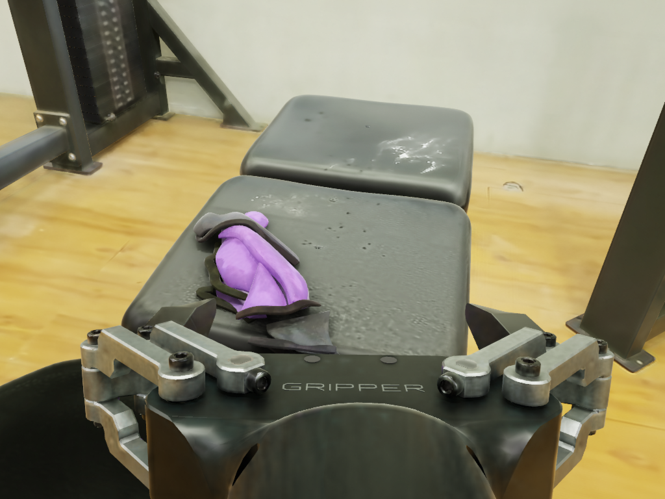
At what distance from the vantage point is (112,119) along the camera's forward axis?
1.569m

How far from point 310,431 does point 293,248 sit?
337mm

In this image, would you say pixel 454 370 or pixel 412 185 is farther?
pixel 412 185

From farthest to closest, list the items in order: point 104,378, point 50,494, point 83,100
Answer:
point 83,100, point 50,494, point 104,378

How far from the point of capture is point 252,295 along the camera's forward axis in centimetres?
36.0

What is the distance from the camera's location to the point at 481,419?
113 millimetres

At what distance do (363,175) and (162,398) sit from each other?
1.402ft

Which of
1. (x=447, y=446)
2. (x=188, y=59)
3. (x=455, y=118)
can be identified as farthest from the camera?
(x=188, y=59)

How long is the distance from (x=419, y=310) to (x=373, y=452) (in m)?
0.298

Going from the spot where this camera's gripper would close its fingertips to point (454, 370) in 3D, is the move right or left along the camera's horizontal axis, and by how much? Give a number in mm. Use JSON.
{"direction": "right", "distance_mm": 24}

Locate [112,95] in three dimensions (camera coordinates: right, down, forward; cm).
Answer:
(-63.4, -44.3, 155.9)

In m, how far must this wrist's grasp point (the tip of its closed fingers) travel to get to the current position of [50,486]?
0.169

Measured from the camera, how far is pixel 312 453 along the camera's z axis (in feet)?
0.267

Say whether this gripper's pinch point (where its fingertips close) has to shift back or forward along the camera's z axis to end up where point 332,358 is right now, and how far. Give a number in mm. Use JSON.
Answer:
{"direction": "back", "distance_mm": 95}

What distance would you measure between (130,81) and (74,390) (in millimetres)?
1514

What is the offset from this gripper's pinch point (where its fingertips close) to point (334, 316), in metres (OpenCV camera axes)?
(-0.002, 0.024, 0.127)

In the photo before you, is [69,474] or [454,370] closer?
[454,370]

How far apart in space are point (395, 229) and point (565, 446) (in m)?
0.308

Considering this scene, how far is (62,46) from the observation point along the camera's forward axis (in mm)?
1331

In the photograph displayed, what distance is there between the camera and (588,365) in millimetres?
142

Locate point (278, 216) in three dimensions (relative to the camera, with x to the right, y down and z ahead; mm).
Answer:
(-46, -28, 459)

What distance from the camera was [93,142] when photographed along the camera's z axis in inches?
59.60

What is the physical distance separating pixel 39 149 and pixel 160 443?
1423 mm

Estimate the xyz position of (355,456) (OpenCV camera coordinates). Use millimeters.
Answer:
(3, 30, 78)

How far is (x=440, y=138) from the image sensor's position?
1.946ft

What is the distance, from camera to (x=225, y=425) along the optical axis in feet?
0.358
